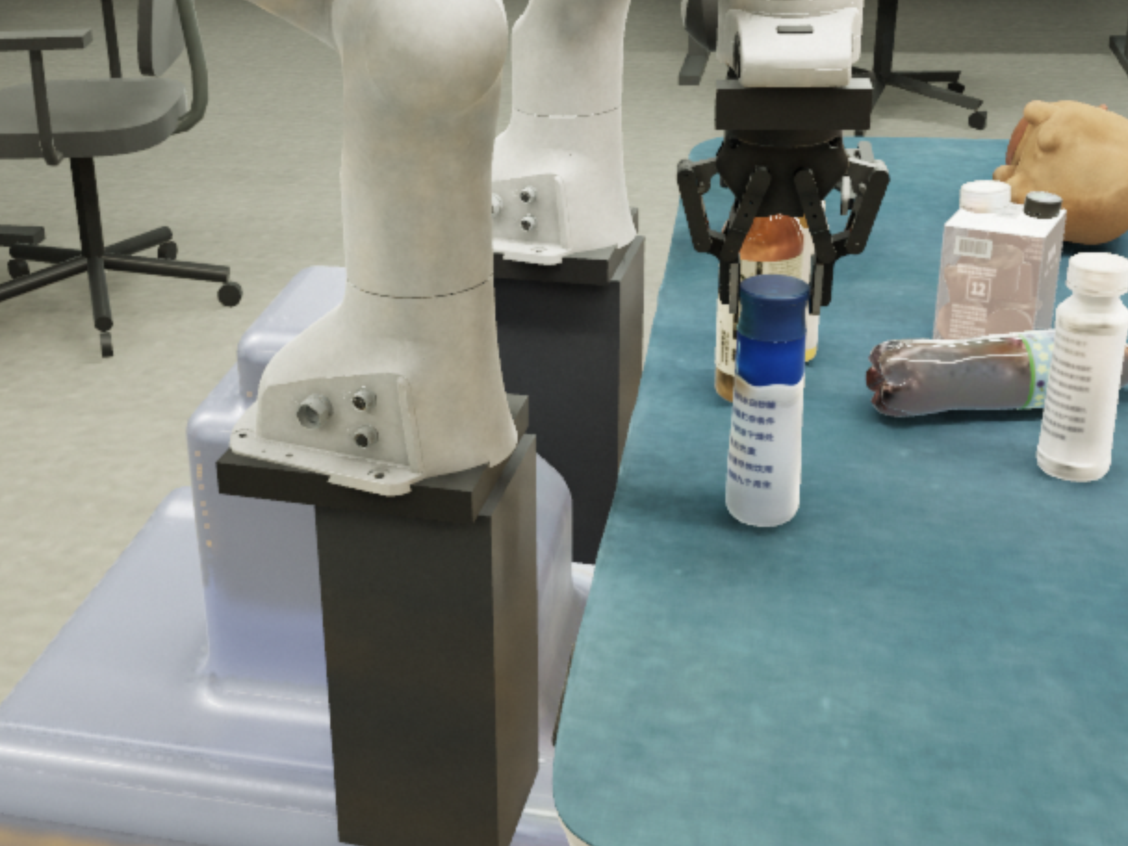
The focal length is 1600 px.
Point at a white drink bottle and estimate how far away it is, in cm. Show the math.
Location: (1088, 405)
Edge pixels: (1071, 480), (1096, 296)
Apparent size = sqrt((1096 - 1071)**2 + (480 - 296)**2) = 186 px
Physical size ~ 13.9 cm
Depth = focal length * physical size / apparent size = 1600 * 13.9 / 186 = 119.6 cm
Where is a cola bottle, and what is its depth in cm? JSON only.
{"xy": [897, 377], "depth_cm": 126.0}
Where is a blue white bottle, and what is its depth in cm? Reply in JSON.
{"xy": [780, 379], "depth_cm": 108.9}
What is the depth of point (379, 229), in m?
1.14
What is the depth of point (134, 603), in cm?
176.6
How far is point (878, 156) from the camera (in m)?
1.94
